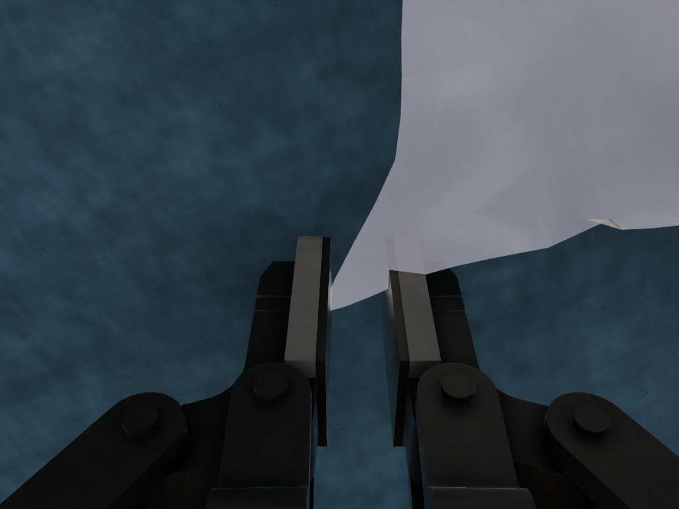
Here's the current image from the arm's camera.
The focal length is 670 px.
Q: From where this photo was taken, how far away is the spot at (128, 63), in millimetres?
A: 148 mm.
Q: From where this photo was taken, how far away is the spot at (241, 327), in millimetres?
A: 183 mm.
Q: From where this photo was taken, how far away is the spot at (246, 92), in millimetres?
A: 152 mm.
